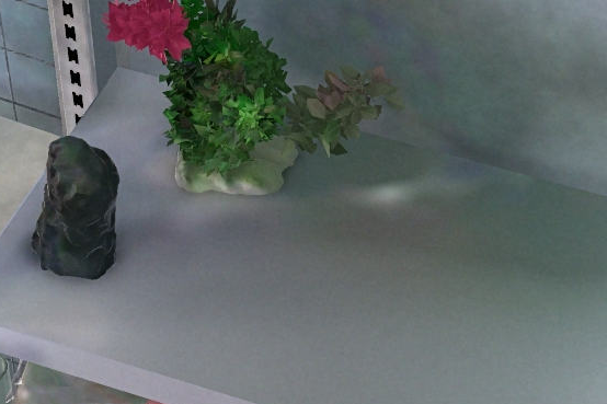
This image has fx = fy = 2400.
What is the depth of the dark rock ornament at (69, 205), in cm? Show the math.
Physical span ≈ 5.5 cm
Edge pixels: (42, 201), (115, 213)
Span in pixels = √((115 − 42)² + (213 − 201)²) = 74 px
Depth = focal length × physical span / span in pixels = 2400 × 5.5 / 74 = 178.4 cm
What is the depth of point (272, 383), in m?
1.717
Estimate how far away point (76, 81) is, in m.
1.962
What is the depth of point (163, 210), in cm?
184.5
